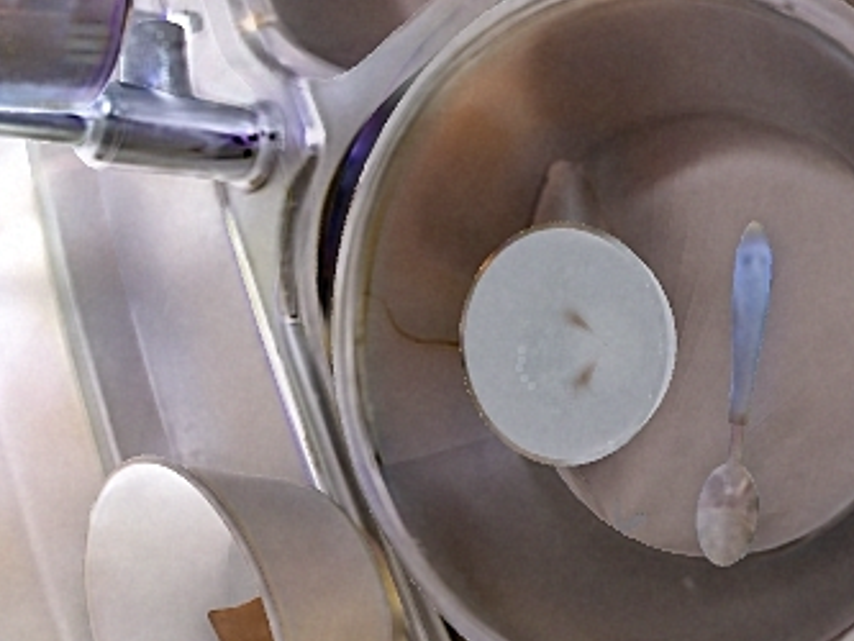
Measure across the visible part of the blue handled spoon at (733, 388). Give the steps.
Physical size: about 15.3 cm
Edges: (725, 566), (741, 235)
Size in pixels = sqrt((741 - 725)^2 + (566 - 235)^2) = 331 px
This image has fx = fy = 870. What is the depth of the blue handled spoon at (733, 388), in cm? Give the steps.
Depth = focal length * physical size / size in pixels = 870 * 15.3 / 331 = 40.2 cm
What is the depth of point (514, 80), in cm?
38.8
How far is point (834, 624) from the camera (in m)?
0.301
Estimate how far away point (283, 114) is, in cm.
44.8
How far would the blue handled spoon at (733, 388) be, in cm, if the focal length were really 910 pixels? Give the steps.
Depth = focal length * physical size / size in pixels = 910 * 15.3 / 331 = 42.1 cm
